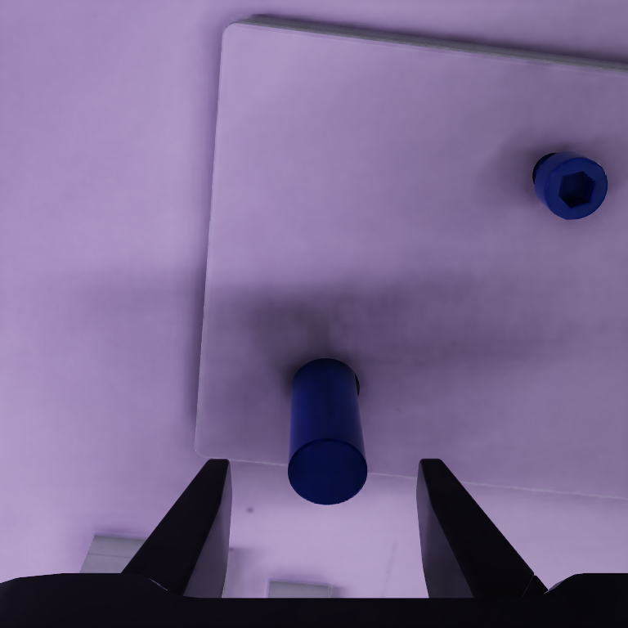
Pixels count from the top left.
Give the range difference of the point at (544, 352) relative to the small blue fastener at (582, 176).
=> The gap is 27 mm.
When you look at this picture and think about how far things are from the camera, which would you say is nearer, the point at (125, 300) or the short blue cylinder at (320, 397)?
=> The short blue cylinder at (320, 397) is closer to the camera.
From this vantage point, how far off is the point at (554, 502)?
=> Depth: 211 mm.
